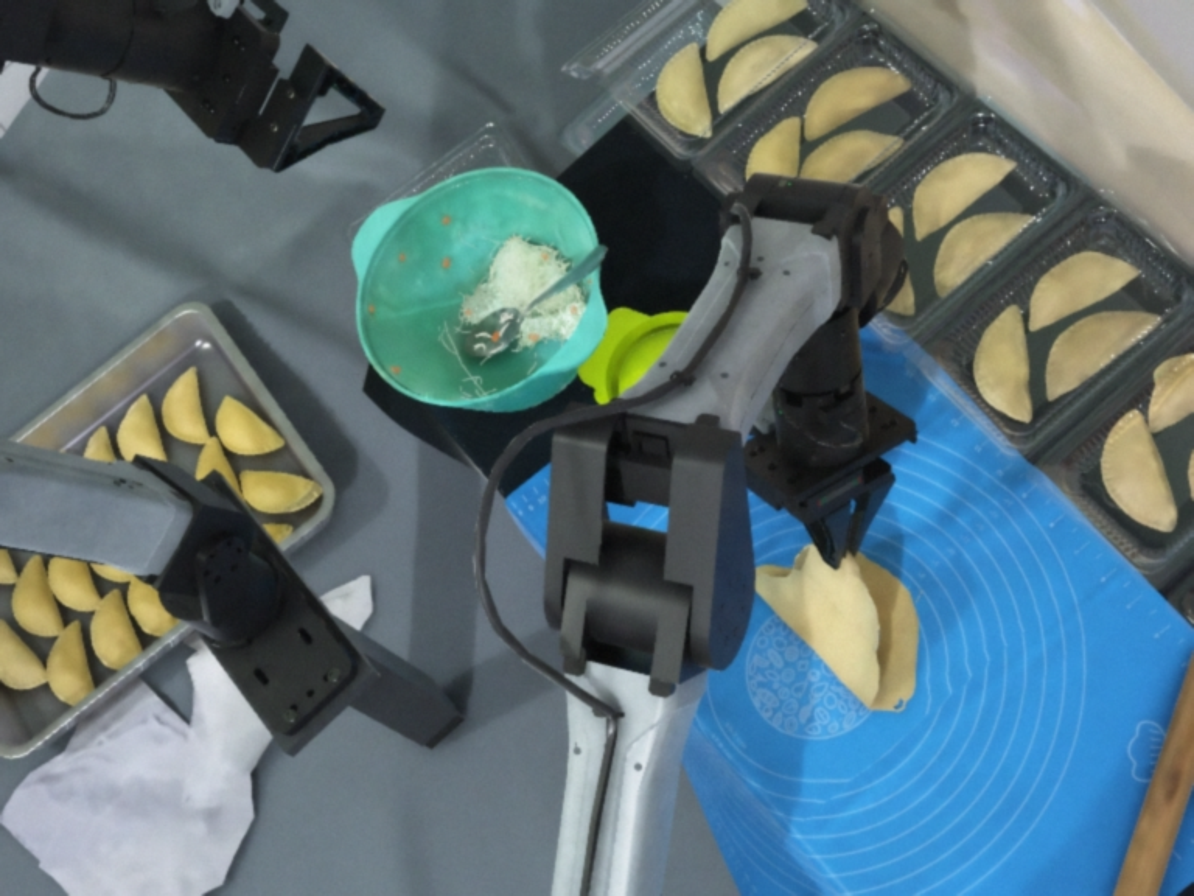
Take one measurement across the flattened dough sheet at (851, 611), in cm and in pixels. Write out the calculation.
True size ≈ 11.3 cm
Edge pixels: (797, 555), (915, 677)
Size in the image = √((915 − 797)² + (677 − 555)²) = 170 px
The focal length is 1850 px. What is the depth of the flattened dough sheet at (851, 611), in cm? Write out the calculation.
Depth = focal length × true size ÷ size in the image = 1850 × 11.3 ÷ 170 = 123.0 cm
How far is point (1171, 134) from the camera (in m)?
1.143
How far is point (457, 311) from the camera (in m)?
1.441
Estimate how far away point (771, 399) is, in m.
1.133
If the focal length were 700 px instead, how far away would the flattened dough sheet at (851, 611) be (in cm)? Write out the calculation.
Depth = focal length × true size ÷ size in the image = 700 × 11.3 ÷ 170 = 46.5 cm
